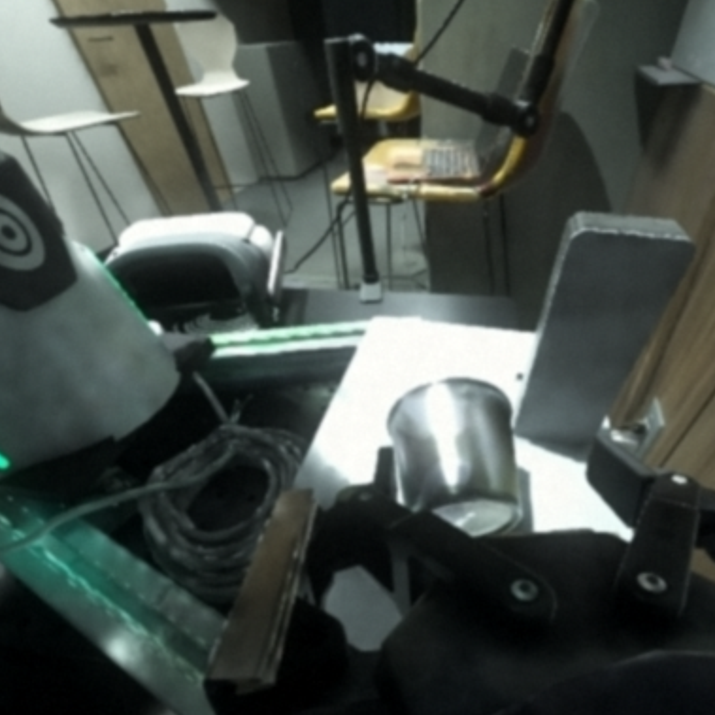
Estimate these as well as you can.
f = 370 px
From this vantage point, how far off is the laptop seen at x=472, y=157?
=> The laptop seen at x=472, y=157 sits 105.5 centimeters from the camera.
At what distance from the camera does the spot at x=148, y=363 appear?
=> The photo places the spot at x=148, y=363 at a depth of 31.2 centimeters.
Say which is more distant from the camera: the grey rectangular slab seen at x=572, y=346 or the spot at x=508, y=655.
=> Checking the grey rectangular slab seen at x=572, y=346 against the spot at x=508, y=655, the farther from the camera turns out to be the grey rectangular slab seen at x=572, y=346.
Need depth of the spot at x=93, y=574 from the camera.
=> The spot at x=93, y=574 appears at a camera distance of 22.0 centimeters.
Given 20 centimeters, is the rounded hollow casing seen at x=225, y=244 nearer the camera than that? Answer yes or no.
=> No
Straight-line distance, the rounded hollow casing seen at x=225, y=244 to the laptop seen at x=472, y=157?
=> The distance of the rounded hollow casing seen at x=225, y=244 from the laptop seen at x=472, y=157 is about 80.2 centimeters.
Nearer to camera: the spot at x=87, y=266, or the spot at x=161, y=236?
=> The spot at x=87, y=266 and the spot at x=161, y=236 differ in depth, and the closer of them is the spot at x=87, y=266.
